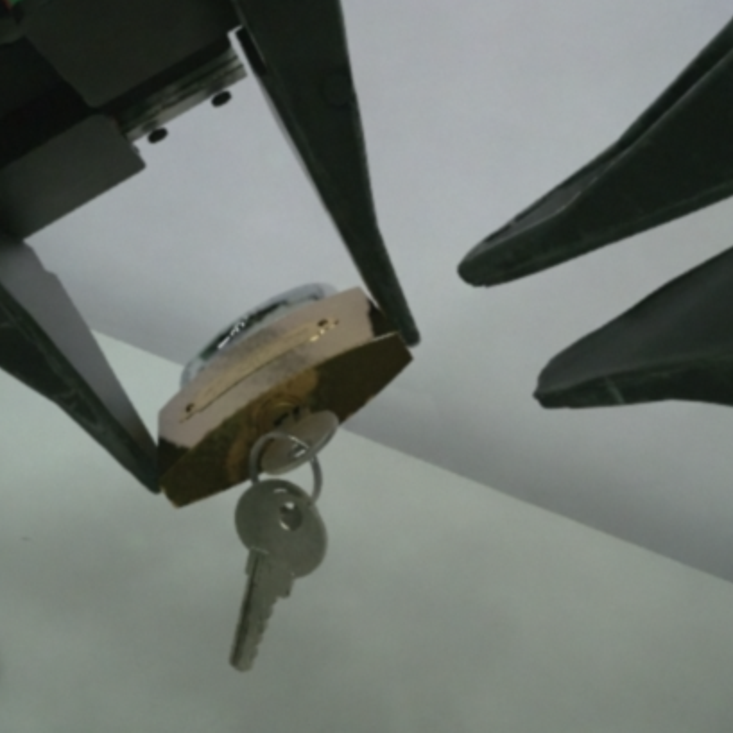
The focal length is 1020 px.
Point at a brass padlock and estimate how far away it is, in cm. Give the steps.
Location: (355, 352)
Endpoints: (158, 450), (383, 313)
Size in the image = √((383 − 158)² + (450 − 313)²) = 263 px
Actual size ≈ 6.6 cm
Distance from the camera = focal length × actual size / size in the image = 1020 × 6.6 / 263 = 25.6 cm
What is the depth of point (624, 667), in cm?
54.6
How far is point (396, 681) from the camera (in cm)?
46.9
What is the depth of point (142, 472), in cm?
25.9
